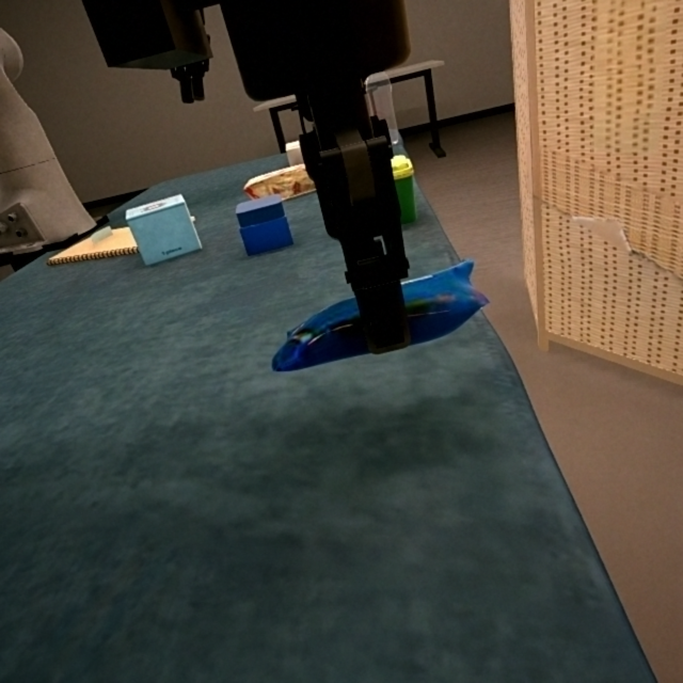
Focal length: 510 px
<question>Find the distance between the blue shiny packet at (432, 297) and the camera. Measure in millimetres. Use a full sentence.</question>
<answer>The blue shiny packet at (432, 297) is at a depth of 262 millimeters.</answer>
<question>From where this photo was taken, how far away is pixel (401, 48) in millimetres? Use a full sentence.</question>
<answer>Relative to the camera, pixel (401, 48) sits at a depth of 205 millimeters.</answer>
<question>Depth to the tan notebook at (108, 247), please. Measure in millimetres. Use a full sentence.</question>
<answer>The image puts the tan notebook at (108, 247) at a depth of 852 millimeters.</answer>
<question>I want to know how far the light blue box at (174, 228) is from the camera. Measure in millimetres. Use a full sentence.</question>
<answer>By my estimate, the light blue box at (174, 228) is 718 millimeters from the camera.</answer>
